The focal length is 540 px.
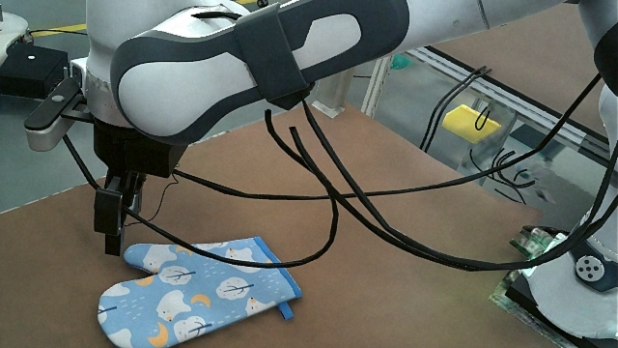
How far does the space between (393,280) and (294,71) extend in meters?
0.522

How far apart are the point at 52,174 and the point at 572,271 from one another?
175.2 cm

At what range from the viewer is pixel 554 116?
1510 mm

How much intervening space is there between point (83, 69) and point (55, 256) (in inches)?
11.80

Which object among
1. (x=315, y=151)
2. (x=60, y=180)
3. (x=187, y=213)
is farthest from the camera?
(x=60, y=180)

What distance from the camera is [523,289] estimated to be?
86.5 cm

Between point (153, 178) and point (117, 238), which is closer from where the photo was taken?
point (117, 238)

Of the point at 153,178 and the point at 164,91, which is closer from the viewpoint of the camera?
the point at 164,91

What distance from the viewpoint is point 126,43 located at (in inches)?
17.41

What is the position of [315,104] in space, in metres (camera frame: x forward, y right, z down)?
(1.229, 0.014, -0.156)

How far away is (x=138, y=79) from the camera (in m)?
0.433

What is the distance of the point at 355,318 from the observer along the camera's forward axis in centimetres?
77.9

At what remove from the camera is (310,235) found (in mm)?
895

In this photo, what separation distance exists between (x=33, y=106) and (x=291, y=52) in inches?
85.04

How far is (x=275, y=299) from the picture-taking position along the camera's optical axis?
29.84 inches

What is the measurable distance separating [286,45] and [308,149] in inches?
27.04

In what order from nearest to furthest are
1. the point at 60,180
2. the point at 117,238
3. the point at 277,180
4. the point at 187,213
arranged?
the point at 117,238
the point at 187,213
the point at 277,180
the point at 60,180

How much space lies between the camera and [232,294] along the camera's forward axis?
2.452 feet

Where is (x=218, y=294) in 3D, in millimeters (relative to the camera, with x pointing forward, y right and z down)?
(743, -124, 164)

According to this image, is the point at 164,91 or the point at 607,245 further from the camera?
the point at 607,245

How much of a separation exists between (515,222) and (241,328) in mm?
594

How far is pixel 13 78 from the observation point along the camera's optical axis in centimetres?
205.1

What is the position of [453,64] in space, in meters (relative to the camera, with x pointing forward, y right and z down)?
(1.658, 0.441, -0.335)
